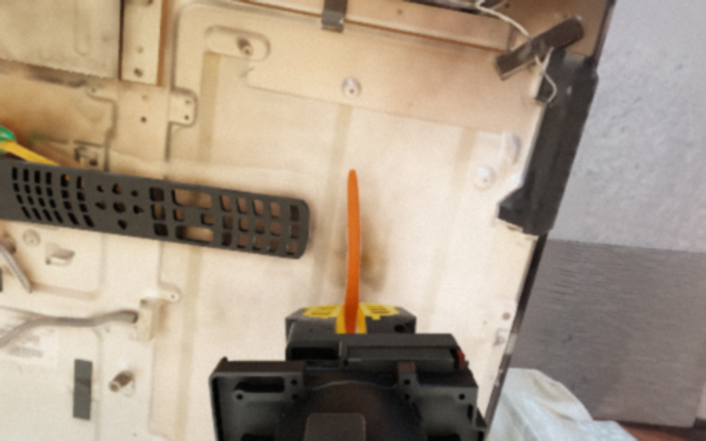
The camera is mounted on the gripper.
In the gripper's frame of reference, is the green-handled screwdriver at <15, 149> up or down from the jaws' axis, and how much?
11.3 cm up

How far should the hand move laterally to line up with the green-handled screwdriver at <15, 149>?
25.3 cm left

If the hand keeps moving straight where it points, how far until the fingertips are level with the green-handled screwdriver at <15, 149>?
3.9 cm

